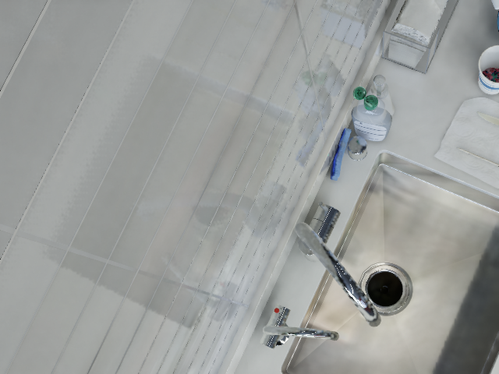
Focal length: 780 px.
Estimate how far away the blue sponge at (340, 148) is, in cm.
176.6
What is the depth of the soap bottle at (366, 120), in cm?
173.6
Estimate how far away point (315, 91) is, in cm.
138.5
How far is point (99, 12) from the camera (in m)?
0.556
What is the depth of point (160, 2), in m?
0.643
